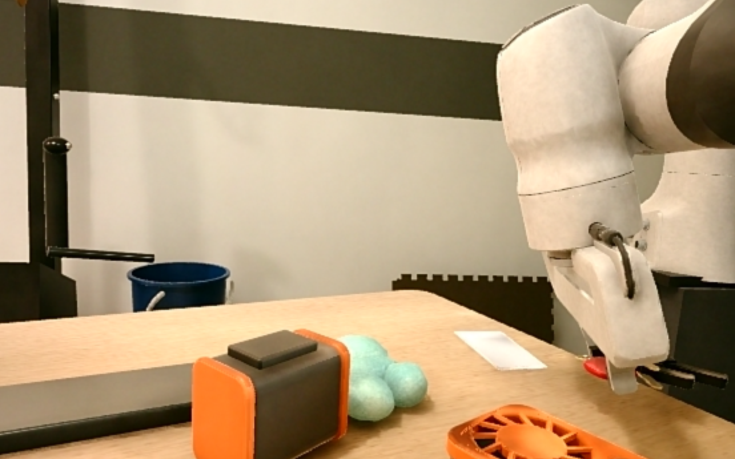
[request] From this vantage point, how far off is the grey orange box at pixel (x=261, y=385)? Answer in m. Return JSON.
[reply] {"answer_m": 0.319}
[request] What's the distance from my viewpoint to point (x=187, y=273)? Answer in m. Return JSON.
[reply] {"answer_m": 1.630}
[request] in the picture how much farther away the flat white rectangle at pixel (x=491, y=347) is than point (x=542, y=391)
Answer in m. Return JSON.
[reply] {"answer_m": 0.102}
[request] Find the depth of point (x=196, y=224). Answer in m. Return JSON.
[reply] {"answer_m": 1.698}
